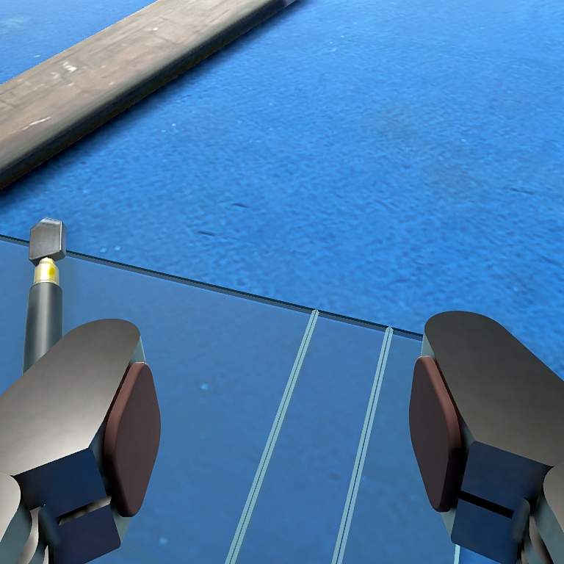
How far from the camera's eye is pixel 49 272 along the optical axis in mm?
228

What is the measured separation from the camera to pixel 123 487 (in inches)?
4.49

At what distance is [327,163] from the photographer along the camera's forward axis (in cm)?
29.2

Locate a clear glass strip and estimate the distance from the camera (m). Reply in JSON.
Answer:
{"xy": [314, 498], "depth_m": 0.175}

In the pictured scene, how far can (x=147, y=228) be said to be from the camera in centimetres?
26.6

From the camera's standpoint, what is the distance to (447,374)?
0.119m

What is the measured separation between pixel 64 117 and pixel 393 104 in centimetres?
19.6

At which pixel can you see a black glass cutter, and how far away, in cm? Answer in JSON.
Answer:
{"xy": [47, 247], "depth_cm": 24.0}

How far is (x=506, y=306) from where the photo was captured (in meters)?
0.230

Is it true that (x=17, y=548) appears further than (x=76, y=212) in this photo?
No

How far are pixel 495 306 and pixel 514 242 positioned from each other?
0.041 m

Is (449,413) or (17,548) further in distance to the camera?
(449,413)

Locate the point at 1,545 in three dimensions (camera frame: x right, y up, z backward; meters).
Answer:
(-0.046, -0.043, -0.085)

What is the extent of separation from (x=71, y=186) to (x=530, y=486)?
0.870 ft

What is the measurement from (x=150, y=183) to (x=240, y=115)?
0.250ft

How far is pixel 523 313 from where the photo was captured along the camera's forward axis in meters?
0.227

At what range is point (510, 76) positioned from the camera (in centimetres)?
33.8

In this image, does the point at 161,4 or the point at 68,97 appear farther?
the point at 161,4

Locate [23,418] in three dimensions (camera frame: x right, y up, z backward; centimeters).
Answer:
(-5.5, -2.9, -11.1)
